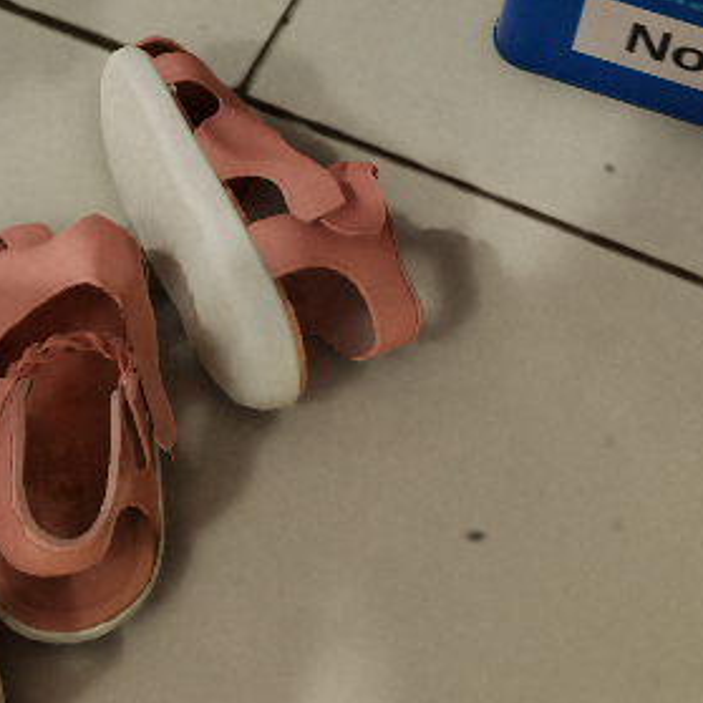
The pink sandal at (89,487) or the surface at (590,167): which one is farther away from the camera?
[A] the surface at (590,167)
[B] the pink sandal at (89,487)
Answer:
A
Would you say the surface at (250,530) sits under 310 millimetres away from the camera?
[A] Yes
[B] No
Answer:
B
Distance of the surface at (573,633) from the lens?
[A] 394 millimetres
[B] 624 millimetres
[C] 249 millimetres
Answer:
B
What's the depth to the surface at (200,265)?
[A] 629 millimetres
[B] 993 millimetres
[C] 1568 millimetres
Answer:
A
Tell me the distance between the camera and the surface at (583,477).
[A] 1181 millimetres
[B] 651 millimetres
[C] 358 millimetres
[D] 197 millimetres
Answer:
B
